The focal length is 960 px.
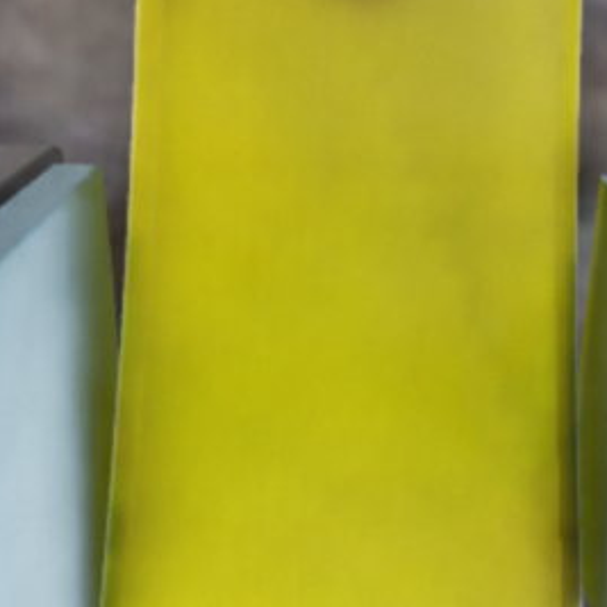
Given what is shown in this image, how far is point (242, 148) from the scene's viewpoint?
56 mm

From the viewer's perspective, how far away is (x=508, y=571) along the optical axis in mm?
61

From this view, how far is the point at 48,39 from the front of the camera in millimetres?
91

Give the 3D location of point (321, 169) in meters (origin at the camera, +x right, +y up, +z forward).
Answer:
(0.001, 0.008, 0.057)

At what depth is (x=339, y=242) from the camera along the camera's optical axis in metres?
0.057

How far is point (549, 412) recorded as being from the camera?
0.194 ft

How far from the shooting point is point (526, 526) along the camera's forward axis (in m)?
0.060

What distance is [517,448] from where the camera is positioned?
2.34 inches

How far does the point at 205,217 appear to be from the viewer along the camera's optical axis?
57mm

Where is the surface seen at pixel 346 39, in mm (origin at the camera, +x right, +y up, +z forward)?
(3, 15, 55)

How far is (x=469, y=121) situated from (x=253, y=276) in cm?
1.6

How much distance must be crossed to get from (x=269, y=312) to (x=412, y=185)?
1.1 cm

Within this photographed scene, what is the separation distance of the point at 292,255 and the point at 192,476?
1.5 centimetres

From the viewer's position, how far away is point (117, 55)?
0.300ft

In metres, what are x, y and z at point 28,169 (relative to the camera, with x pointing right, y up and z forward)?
(-0.017, 0.008, 0.061)
